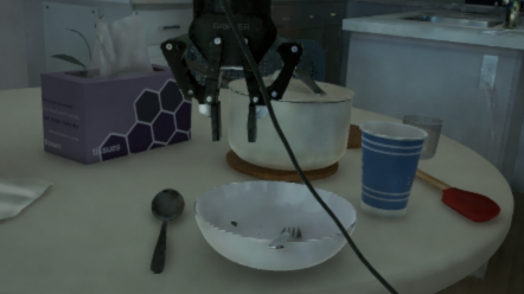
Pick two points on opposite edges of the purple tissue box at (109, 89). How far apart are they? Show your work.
True size ≈ 19.3 cm
Endpoints: (96, 34), (125, 155)
Size in the image = √((125 - 96)² + (155 - 34)²) = 124 px
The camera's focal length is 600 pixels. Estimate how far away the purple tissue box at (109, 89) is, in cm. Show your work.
Depth = focal length × true size / size in the image = 600 × 19.3 / 124 = 93.4 cm
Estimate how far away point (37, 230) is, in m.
0.670
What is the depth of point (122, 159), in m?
0.943
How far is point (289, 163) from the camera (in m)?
0.899
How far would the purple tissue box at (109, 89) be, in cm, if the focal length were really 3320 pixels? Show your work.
Depth = focal length × true size / size in the image = 3320 × 19.3 / 124 = 516.7 cm
